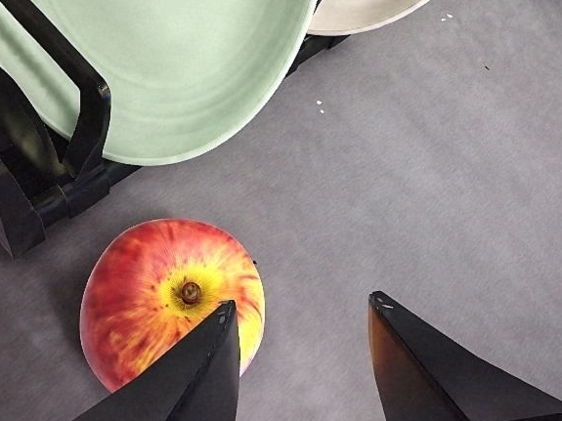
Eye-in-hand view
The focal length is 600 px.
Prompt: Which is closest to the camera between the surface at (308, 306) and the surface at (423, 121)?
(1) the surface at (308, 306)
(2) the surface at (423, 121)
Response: (1)

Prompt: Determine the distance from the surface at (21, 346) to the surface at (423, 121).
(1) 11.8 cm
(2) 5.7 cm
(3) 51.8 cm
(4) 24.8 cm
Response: (4)

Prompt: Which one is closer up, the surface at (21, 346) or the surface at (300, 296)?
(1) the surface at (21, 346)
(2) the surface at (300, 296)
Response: (1)

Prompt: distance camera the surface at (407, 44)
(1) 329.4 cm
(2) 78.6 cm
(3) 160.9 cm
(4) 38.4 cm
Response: (4)

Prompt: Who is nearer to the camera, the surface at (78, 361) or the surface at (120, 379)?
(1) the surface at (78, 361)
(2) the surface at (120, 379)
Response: (2)

